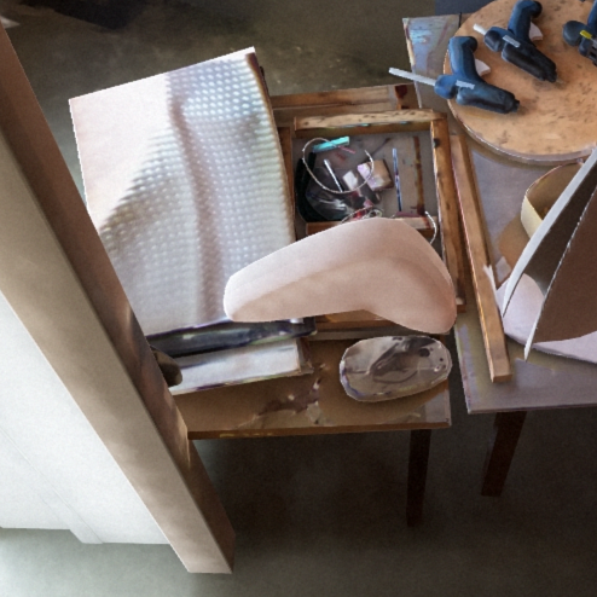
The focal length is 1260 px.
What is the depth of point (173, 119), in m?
2.211
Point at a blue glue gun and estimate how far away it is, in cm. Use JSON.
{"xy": [513, 42], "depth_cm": 226.0}
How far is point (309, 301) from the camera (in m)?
1.511
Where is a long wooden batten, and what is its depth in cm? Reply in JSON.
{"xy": [498, 363], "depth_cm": 204.6}
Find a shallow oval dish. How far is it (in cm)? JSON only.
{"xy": [360, 377], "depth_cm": 206.4}
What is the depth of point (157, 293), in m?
2.080
